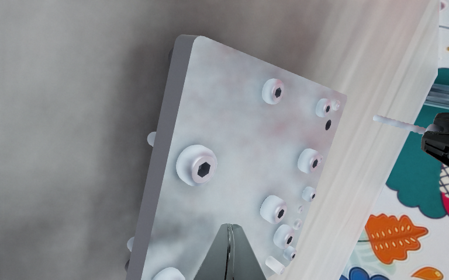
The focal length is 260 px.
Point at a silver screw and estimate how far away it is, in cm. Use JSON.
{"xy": [271, 204], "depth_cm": 11.9}
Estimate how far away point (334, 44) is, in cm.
19.9
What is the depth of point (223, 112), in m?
0.087
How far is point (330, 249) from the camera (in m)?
0.370
